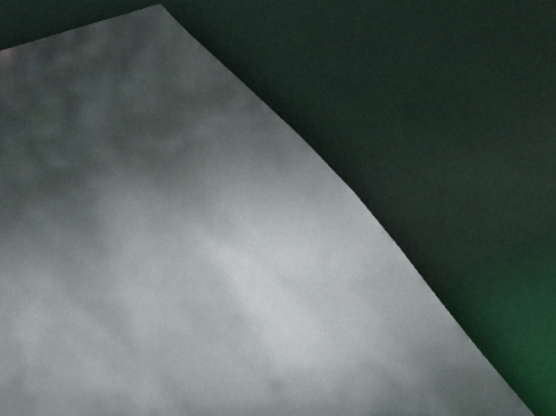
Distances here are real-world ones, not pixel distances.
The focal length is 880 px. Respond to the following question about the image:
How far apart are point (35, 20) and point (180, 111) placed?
0.037 metres

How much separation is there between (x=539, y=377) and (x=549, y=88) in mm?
49

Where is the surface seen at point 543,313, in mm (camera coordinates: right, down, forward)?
(35, 14, 118)

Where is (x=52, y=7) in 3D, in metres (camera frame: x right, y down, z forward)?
(-0.038, -0.034, 0.150)

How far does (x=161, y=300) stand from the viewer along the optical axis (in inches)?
4.38

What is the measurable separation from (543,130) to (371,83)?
2.7 cm

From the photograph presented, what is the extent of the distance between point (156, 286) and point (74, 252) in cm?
1.2

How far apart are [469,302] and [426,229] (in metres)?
0.012

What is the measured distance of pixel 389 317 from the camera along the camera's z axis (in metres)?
0.111

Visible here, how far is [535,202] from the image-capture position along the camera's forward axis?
12.8cm

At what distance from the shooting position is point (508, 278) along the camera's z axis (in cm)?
12.1

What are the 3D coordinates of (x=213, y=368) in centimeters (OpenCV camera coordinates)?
(-0.8, 1.9, 10.6)

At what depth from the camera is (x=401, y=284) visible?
114mm

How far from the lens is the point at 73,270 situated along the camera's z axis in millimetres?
113

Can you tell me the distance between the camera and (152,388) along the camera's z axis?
0.105m

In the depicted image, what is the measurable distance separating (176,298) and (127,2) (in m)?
0.062

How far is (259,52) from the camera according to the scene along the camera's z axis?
0.144 m

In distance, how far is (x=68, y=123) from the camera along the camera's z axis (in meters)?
0.127
